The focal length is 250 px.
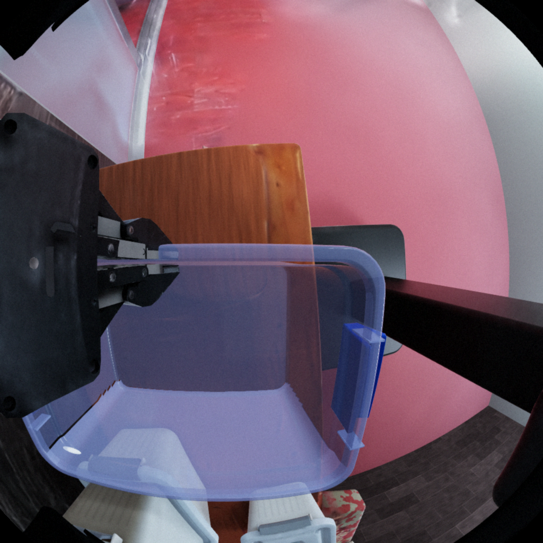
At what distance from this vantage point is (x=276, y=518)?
28.4 centimetres

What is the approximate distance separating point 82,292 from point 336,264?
90.4 cm

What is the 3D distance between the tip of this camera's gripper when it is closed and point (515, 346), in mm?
504

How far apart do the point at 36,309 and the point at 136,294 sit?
68mm

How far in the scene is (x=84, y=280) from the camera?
0.065 m

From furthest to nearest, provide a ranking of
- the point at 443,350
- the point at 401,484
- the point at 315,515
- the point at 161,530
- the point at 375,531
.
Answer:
the point at 401,484
the point at 375,531
the point at 443,350
the point at 315,515
the point at 161,530

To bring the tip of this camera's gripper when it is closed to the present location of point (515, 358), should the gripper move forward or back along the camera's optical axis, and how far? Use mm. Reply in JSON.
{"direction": "forward", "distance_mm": 91}

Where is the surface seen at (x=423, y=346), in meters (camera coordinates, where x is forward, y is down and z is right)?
(0.510, 0.184, 0.373)

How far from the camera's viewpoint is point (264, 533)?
23.8 centimetres

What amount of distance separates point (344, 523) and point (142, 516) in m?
1.040

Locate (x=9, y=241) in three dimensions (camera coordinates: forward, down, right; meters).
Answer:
(0.037, -0.008, -0.065)

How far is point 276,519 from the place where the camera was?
283 mm

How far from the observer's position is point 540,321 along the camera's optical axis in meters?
0.227

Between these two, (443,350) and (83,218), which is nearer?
(83,218)

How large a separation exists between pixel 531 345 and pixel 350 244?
28.98 inches

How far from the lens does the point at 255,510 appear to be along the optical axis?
1.020ft

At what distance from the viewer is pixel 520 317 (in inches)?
10.56

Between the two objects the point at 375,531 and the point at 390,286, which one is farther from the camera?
the point at 375,531

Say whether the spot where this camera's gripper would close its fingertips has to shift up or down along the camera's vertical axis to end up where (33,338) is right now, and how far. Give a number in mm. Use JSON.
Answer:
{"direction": "down", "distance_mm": 25}

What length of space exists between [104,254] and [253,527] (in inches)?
19.34

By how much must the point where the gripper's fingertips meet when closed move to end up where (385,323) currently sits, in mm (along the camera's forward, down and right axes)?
(530, 163, 423)

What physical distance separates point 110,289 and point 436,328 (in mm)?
593

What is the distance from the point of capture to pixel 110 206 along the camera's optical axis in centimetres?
9.6

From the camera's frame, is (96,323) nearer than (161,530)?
Yes

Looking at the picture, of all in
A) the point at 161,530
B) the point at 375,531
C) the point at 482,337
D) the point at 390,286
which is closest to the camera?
the point at 161,530

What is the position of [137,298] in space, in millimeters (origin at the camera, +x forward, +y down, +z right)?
(113, 14, -68)

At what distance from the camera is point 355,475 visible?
127.8 centimetres
